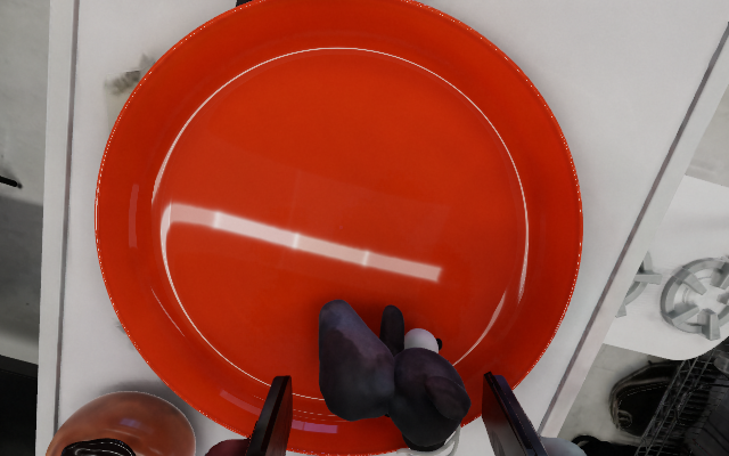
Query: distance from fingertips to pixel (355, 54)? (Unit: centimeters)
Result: Around 13.1 centimeters, I'd say.
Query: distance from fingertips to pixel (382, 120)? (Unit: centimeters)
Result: Around 10.7 centimeters, I'd say.
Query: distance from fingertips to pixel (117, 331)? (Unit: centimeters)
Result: Around 12.6 centimeters, I'd say.
